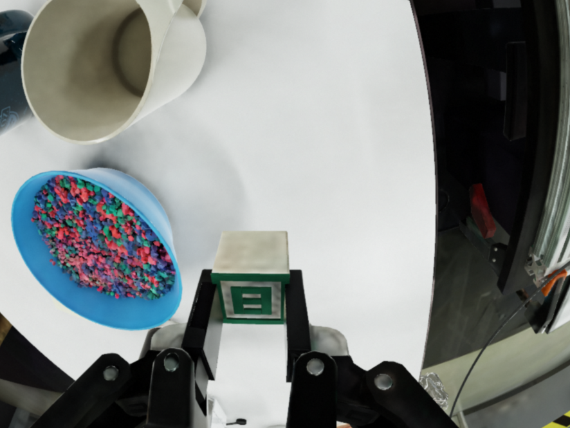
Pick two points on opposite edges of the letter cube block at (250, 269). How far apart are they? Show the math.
True span ≈ 3.9 cm
Endpoints: (250, 231), (250, 324)
Span in the image = 324 - 231 = 93 px
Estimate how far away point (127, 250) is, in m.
0.24
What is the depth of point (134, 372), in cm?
7.2
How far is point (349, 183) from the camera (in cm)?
24.5
